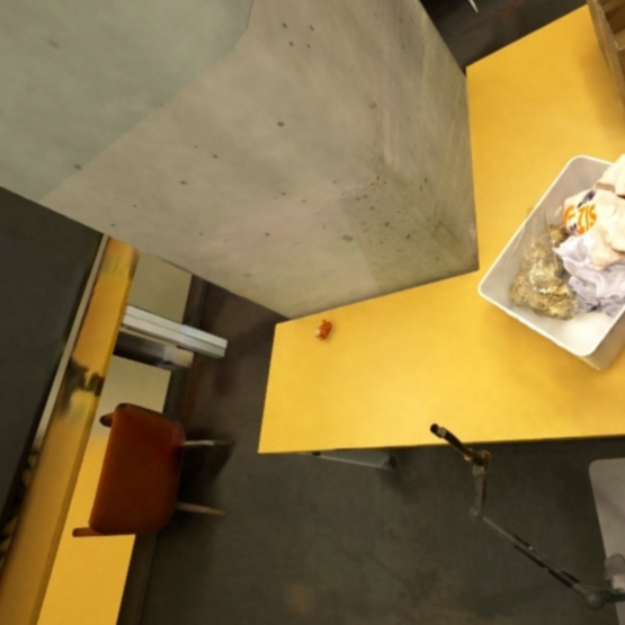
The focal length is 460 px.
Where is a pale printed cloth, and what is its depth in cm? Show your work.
Position in the image: (600, 204)
Edges: (617, 262), (622, 154)
Apparent span = √((622 - 617)² + (262 - 154)²) = 108 px
Actual span ≈ 22.5 cm
Depth = focal length × actual span / apparent span = 460 × 22.5 / 108 = 95.8 cm
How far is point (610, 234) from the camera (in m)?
0.882
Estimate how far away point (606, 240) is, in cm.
89.3
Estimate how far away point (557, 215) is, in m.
1.100
